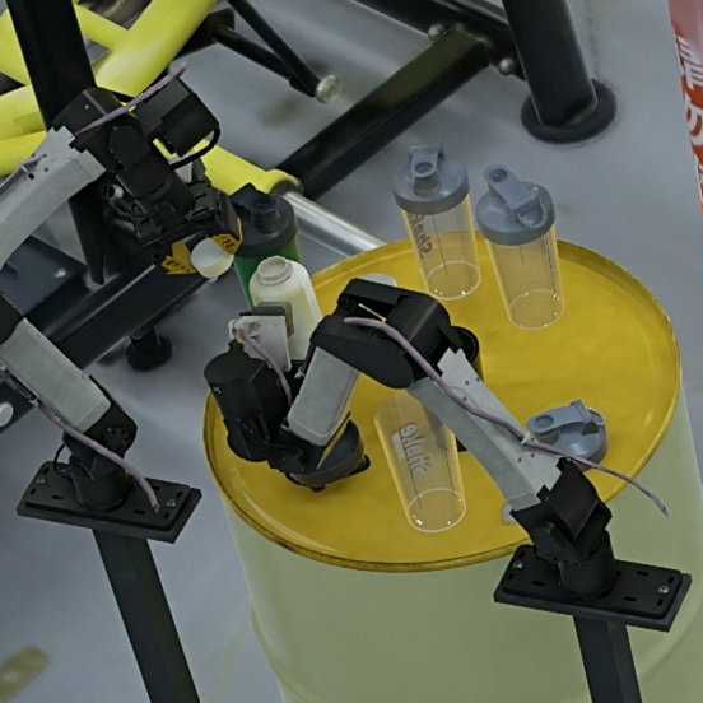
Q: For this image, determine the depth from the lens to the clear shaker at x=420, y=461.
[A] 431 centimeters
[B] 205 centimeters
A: [A] 431 centimeters
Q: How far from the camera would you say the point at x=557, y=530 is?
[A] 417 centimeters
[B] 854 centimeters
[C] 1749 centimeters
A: [A] 417 centimeters
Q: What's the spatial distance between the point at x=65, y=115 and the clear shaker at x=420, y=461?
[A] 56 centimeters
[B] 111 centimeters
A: [A] 56 centimeters
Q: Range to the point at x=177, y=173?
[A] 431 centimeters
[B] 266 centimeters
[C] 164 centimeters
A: [A] 431 centimeters
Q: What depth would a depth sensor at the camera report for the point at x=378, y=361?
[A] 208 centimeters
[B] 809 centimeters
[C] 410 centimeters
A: [C] 410 centimeters
